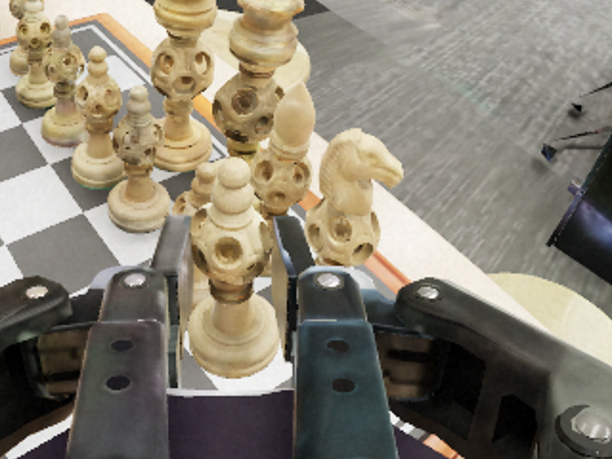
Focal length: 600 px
Taking the spot at pixel (x=79, y=318) as the closer one, how much farther is the spot at pixel (x=188, y=90)? (Unit: inches) Use a full sentence.
Compared with the spot at pixel (x=79, y=318), the spot at pixel (x=188, y=90) is farther from the lens by 6.2 inches.
Check: the spot at pixel (x=274, y=406) nearer than 7.7 inches to camera?
yes
Depth-wise, the spot at pixel (x=438, y=174) or the spot at pixel (x=79, y=186): which comes first? Use a full sentence.
Of the two, the spot at pixel (x=438, y=174) and the spot at pixel (x=79, y=186), the one nearest the camera is the spot at pixel (x=79, y=186).
What's the z-distance of the spot at pixel (x=205, y=230) from the camera? (Unit: inches) Use a full sentence.
The spot at pixel (x=205, y=230) is at a depth of 5.5 inches.
how far away is the spot at pixel (x=318, y=316) from the camera in this shot
(Unit: inches) Use a full sentence.
The photo places the spot at pixel (x=318, y=316) at a depth of 4.0 inches.
